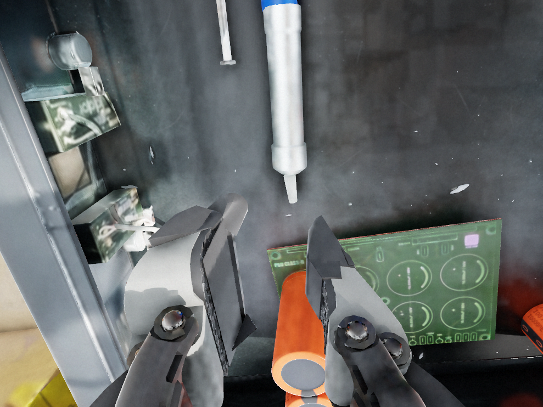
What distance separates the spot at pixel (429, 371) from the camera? Approx. 280 mm.
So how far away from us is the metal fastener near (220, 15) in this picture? Approx. 174 mm.
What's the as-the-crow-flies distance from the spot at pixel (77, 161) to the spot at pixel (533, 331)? Approx. 331 mm.
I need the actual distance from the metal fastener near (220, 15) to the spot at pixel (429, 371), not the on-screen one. Approx. 308 mm.
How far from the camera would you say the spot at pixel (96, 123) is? Approx. 177 mm.
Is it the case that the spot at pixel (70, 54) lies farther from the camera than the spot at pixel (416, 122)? Nope.
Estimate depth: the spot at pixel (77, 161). Approx. 193 mm.
